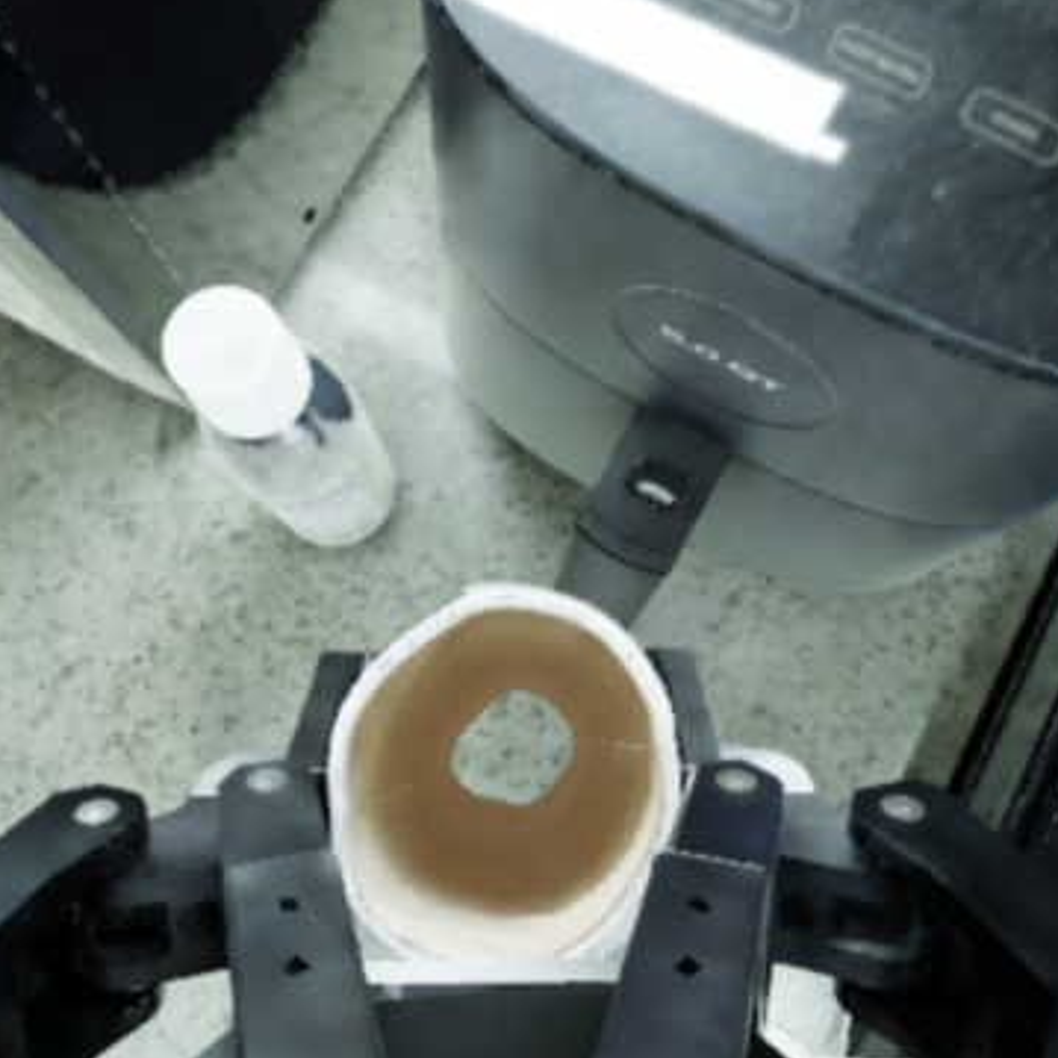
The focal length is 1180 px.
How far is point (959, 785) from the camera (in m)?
0.511
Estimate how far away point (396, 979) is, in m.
0.117
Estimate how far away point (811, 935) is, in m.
0.140
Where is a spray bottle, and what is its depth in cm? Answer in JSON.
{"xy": [328, 493], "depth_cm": 42.7}
